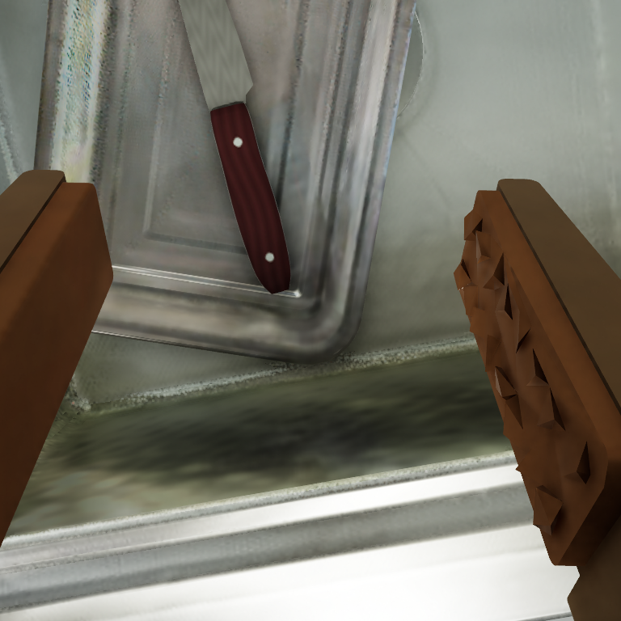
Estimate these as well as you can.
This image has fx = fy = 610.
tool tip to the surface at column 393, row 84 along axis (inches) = 11.7
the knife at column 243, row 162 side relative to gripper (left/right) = left
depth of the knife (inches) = 14.7
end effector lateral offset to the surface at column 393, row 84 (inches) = right 2.1
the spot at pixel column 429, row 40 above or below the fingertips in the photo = above
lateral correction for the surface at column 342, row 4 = right
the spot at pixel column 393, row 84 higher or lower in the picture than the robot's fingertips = higher
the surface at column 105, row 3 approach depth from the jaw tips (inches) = 13.6
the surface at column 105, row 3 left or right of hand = left
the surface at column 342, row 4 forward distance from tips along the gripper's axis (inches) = 13.8
